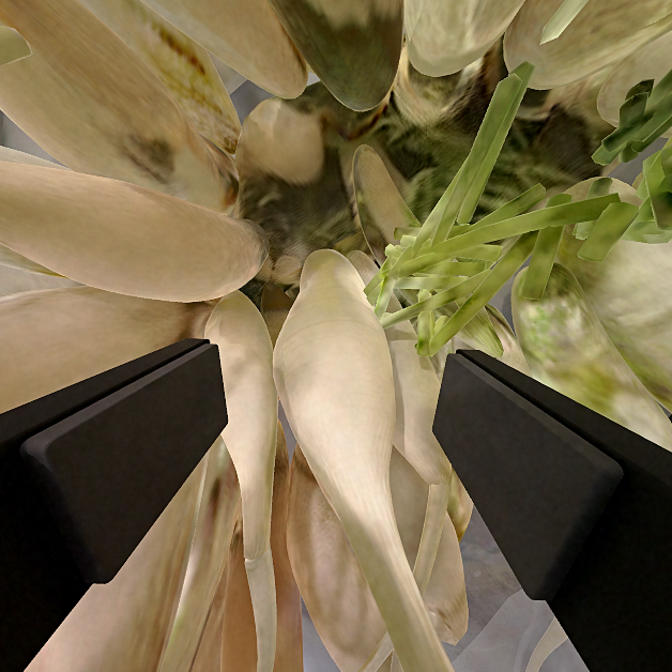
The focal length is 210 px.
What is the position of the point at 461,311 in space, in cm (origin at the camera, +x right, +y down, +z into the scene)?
(4.9, -0.9, 8.0)

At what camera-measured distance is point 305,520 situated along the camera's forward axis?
0.467 feet

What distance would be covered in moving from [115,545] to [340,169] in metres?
0.218

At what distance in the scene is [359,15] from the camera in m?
0.082

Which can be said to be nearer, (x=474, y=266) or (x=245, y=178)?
(x=474, y=266)

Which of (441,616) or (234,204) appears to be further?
(234,204)

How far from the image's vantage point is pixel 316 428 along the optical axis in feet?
0.213

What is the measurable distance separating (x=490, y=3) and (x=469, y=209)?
0.059m

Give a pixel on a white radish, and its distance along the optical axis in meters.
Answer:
(351, 372), 0.072 meters

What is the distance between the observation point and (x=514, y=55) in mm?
101

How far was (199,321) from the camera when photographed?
0.147 m

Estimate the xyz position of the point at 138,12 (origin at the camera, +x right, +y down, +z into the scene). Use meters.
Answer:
(-0.087, -0.143, 0.093)

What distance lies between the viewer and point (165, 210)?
0.074 m

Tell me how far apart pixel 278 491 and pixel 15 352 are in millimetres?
148

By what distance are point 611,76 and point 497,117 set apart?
10.5cm

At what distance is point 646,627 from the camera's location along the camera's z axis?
0.072 ft

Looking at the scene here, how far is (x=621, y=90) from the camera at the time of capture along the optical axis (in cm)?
9.4

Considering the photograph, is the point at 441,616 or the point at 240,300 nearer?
the point at 441,616
